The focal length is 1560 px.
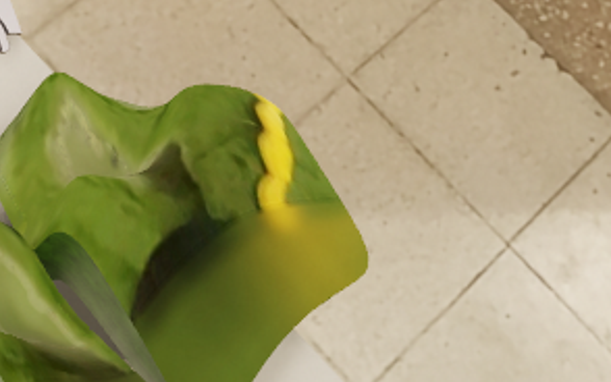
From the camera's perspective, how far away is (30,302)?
0.678 m

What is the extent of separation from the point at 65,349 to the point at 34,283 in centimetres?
3.4

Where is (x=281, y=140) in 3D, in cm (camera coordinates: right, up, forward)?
(-1.1, 2.3, 70.6)

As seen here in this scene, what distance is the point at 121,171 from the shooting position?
2.342ft

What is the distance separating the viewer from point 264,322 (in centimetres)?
68.2

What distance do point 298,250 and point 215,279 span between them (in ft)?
0.143

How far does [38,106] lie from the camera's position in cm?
69.4

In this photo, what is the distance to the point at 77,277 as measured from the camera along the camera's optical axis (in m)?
0.694

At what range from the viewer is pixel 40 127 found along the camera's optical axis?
694mm

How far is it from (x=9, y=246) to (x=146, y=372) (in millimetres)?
83

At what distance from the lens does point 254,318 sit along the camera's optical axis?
680 millimetres

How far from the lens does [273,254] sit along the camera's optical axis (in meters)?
0.685

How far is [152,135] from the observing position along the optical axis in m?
0.706

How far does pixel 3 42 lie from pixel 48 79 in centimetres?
6.7

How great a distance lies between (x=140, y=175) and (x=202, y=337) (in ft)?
0.246

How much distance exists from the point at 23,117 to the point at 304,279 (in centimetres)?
14.6

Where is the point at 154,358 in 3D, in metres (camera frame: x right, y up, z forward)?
(-0.064, -0.072, 0.665)

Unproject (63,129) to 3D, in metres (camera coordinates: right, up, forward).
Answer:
(-0.109, 0.028, 0.696)
